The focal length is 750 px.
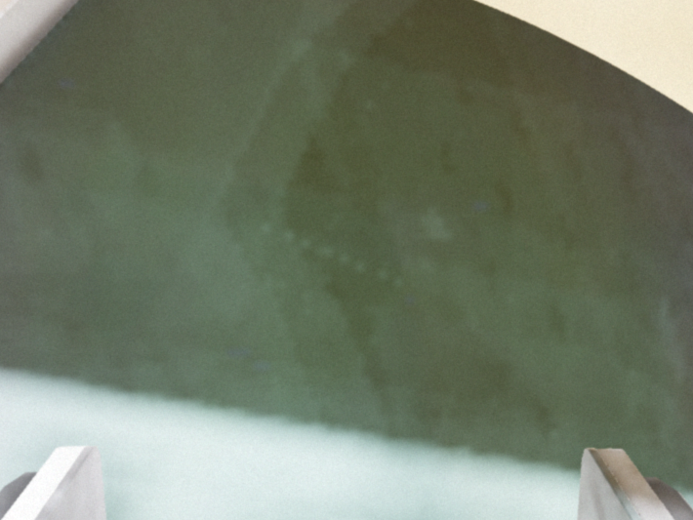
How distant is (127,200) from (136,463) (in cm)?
8.6

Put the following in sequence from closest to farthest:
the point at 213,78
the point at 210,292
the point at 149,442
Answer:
the point at 149,442
the point at 210,292
the point at 213,78

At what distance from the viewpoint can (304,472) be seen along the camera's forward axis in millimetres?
201

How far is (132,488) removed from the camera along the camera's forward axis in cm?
19.0

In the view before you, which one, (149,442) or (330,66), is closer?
(149,442)

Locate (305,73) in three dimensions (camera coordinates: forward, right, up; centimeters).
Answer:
(28.7, -1.6, 7.1)

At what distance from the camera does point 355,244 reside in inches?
9.71

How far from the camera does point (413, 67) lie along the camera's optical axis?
30.1 centimetres

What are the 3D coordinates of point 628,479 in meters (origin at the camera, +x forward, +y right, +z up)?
(0.118, 0.045, -0.035)

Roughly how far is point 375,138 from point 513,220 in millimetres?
59

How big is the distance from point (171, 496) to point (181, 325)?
5.0 centimetres

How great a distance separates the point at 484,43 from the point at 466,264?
0.118 m

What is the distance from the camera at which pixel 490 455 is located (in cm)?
21.5

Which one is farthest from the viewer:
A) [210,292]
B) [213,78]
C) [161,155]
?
[213,78]

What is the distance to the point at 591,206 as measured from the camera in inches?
10.98

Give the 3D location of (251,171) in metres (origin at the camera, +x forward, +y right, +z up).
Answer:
(0.255, -0.032, 0.030)

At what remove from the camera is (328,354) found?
222 millimetres

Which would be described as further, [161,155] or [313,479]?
[161,155]

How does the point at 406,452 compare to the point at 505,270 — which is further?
the point at 505,270

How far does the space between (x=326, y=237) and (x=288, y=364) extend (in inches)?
1.90

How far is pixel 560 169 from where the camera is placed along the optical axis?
286 millimetres

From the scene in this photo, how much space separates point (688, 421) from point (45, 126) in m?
0.229

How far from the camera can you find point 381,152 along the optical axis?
27.2 centimetres
